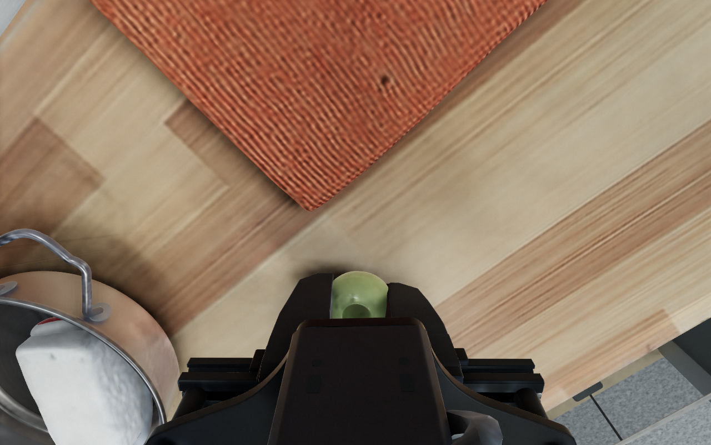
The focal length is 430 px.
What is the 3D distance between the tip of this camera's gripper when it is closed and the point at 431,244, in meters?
0.037

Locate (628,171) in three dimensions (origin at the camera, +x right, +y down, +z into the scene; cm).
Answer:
(9.8, -1.8, 15.2)

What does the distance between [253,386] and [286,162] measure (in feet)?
0.224

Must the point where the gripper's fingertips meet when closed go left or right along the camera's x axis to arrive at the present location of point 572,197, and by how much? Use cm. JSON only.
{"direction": "right", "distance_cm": 7.8}

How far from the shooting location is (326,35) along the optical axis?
12.5cm

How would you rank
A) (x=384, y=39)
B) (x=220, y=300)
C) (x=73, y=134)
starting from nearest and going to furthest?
(x=384, y=39) < (x=73, y=134) < (x=220, y=300)

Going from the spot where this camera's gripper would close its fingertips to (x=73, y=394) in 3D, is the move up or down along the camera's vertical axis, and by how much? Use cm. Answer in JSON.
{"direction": "down", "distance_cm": 2.7}

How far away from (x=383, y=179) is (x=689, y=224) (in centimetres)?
11.7

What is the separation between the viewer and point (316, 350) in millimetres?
82

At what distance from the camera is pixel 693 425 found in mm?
1007

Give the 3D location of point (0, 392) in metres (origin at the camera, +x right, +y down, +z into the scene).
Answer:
(-0.155, 0.074, 0.185)

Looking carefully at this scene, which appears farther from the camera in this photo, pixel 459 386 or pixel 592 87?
pixel 592 87

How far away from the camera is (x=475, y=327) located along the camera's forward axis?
0.177 meters

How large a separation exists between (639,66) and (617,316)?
98 millimetres

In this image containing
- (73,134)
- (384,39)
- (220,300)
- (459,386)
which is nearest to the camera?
(459,386)

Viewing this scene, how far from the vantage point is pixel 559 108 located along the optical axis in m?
0.144

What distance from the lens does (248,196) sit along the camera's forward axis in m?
0.155

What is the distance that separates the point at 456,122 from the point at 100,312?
5.51 inches

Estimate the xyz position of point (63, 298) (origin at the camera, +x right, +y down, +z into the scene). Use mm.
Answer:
(-101, 26, 148)

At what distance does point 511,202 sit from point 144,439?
169 millimetres

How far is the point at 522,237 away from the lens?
0.162 metres

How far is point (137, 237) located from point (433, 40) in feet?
0.413

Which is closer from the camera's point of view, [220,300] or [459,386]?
[459,386]

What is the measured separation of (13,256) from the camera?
16.3cm

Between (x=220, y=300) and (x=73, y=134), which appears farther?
(x=220, y=300)

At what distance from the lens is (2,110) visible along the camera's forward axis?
14.3 centimetres

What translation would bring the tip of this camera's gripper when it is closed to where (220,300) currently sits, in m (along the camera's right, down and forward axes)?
(-0.055, -0.001, 0.009)
